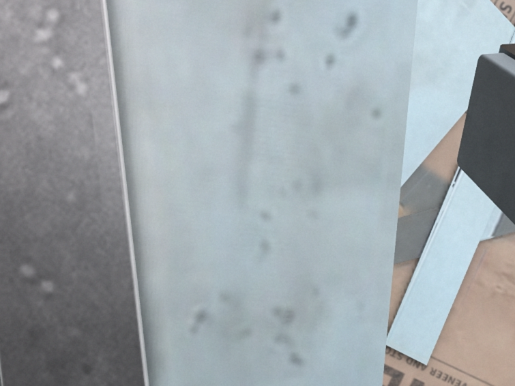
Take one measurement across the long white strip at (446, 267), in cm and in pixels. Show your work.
Real size ≈ 5.1 cm
Edges: (420, 256), (465, 275)
Apparent size = √((465 - 420)² + (275 - 256)²) = 49 px
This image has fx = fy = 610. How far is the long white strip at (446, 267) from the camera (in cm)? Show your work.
Depth = focal length × real size / apparent size = 610 × 5.1 / 49 = 63.5 cm
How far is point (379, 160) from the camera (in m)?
0.12
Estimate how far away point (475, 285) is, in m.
0.63
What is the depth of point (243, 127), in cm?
12.1
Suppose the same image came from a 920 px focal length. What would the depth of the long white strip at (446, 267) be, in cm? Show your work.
Depth = focal length × real size / apparent size = 920 × 5.1 / 49 = 95.8 cm
